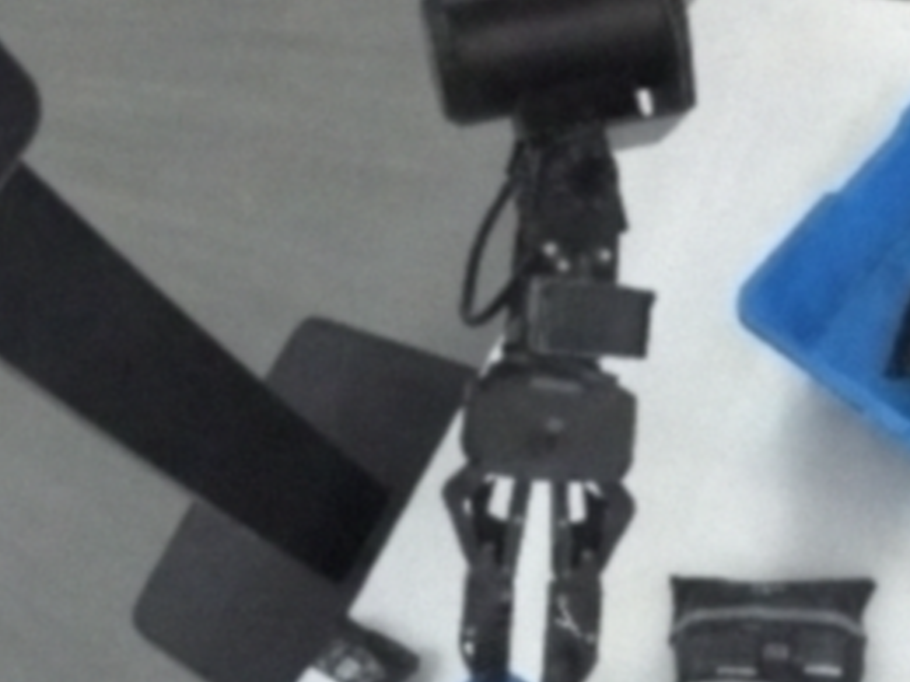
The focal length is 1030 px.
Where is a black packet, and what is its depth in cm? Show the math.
Pixel: (834, 638)
Endpoints: (669, 638), (867, 641)
Span in pixels = √((867 - 669)² + (641 - 638)²) = 198 px
Real span ≈ 12.6 cm
Depth = focal length · real span / span in pixels = 1030 · 12.6 / 198 = 65.5 cm
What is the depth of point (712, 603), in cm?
63.2
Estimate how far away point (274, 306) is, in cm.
204.8
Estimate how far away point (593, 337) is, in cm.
37.1
